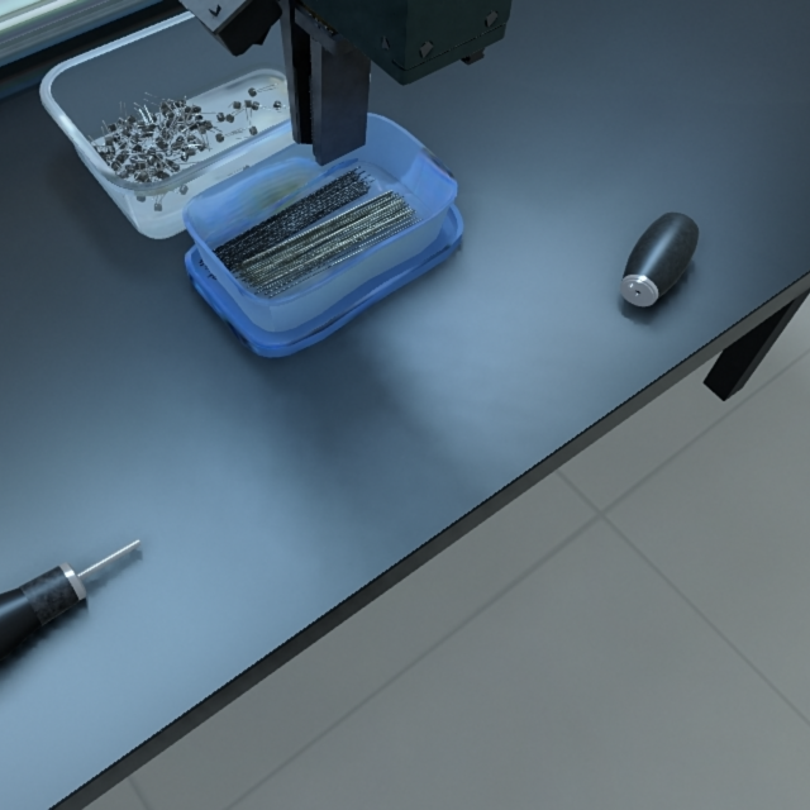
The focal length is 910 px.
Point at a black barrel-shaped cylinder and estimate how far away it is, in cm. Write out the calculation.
Pixel: (672, 257)
Endpoints: (628, 301), (688, 217)
Apparent size = √((688 - 628)² + (301 - 217)²) = 103 px
True size ≈ 5.2 cm
Distance from the camera = focal length · true size / apparent size = 910 · 5.2 / 103 = 45.9 cm
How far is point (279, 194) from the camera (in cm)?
47.1
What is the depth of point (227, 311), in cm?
43.5
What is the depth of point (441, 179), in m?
0.45
